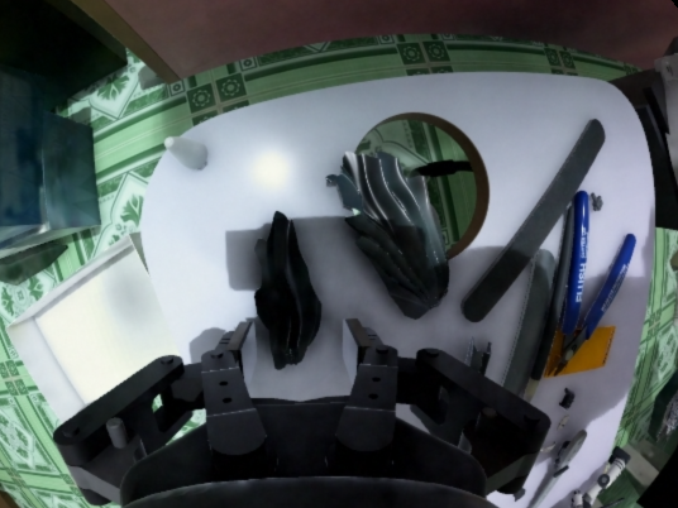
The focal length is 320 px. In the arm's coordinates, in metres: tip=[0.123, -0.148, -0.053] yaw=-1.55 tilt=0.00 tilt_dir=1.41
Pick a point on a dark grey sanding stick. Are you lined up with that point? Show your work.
Dark grey sanding stick: at (506, 269)
Where the gripper would land: (299, 338)
Gap right in the picture ≈ 0.119 m
Gap up in the picture ≈ 0.033 m
Picture right, in the arm's axes = (cos(yaw), sin(yaw)) = (cos(-1.55), sin(-1.55)) = (0.021, -1.000)
Picture up, in the arm's axes = (-sin(yaw), cos(yaw)) = (1.000, 0.021)
Move = gap right × picture right + gap up × picture up = 0.119 × (0.021, -1.000) + 0.033 × (1.000, 0.021) = (0.035, -0.118) m
New position = tip + move = (0.123, -0.148) + (0.035, -0.118) = (0.158, -0.266) m
Distance to move = √(0.035² + (-0.118)²) = 0.123 m
Lined up (within 0.02 m)? 0.123 ≥ 0.02, so no
